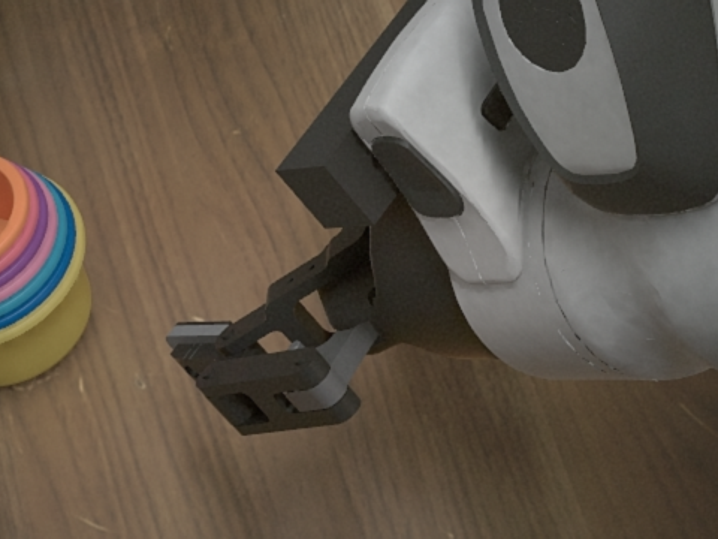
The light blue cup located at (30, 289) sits 0.996 metres from the camera.
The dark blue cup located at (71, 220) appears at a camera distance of 1.017 metres.
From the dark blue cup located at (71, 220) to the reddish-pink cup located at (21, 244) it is 0.032 metres.
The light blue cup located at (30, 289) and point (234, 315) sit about 0.088 metres from each other.
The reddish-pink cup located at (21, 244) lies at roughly 0.991 metres from the camera.
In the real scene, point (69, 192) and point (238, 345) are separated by 0.237 metres, point to point.
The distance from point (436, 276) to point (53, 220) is 0.249 metres.
